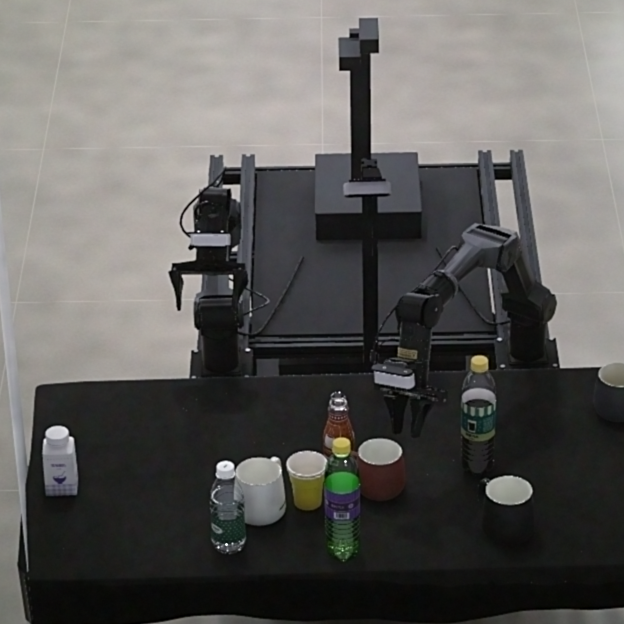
<question>Next, the distance between the clear water bottle at 222,507 and the cola bottle at 477,446.</question>
<answer>Around 0.51 m.</answer>
<question>Determine whether the black cup at 500,511 is located at a distance greater than 2 m from the camera. (yes/no)</question>
<answer>yes</answer>
<question>Say the depth of the point at 468,437.</question>
<answer>4.54 m from the camera.</answer>
<question>How far is the white container at 64,460 to the point at 7,588?</question>
<answer>Close to 1.08 m.</answer>
<question>How far from the camera would you say the white container at 64,460 is?</question>
<answer>The camera is 4.52 m from the white container at 64,460.</answer>
